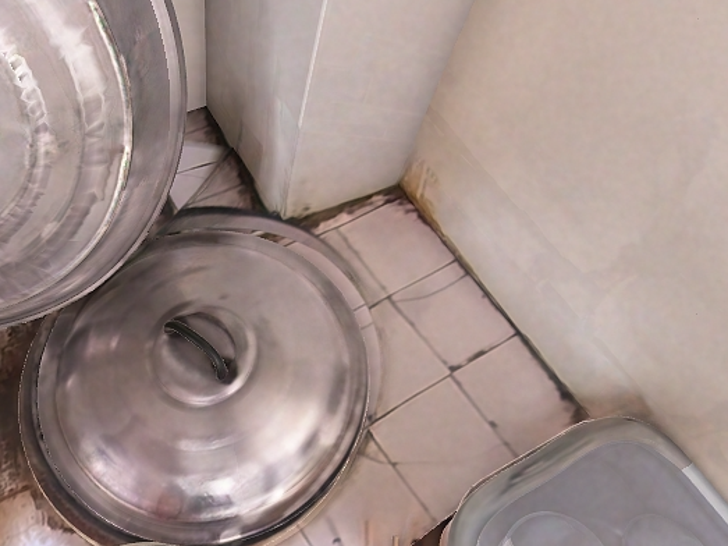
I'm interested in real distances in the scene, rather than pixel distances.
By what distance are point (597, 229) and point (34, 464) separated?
29.76 inches

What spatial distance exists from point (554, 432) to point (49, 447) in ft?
2.269

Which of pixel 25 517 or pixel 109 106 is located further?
pixel 25 517

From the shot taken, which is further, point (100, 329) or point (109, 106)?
point (100, 329)

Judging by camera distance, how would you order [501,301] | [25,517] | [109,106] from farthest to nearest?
1. [501,301]
2. [25,517]
3. [109,106]

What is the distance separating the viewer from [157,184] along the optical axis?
24.50 inches

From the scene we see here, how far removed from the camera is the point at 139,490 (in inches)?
23.83

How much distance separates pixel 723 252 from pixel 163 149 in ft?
1.944

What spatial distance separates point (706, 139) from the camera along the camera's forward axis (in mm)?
582

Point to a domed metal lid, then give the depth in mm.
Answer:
(256,426), 654 mm

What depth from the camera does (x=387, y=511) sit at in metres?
0.707

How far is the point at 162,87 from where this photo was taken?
0.553 m

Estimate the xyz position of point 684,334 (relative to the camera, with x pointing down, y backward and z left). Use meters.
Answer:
(0.071, -0.680, -0.346)

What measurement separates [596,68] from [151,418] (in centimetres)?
64.2

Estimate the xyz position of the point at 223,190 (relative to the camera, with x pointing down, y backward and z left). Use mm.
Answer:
(-143, -904, 248)

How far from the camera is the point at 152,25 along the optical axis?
51.8cm

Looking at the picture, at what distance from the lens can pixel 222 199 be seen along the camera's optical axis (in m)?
0.893

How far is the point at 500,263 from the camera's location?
0.866 m
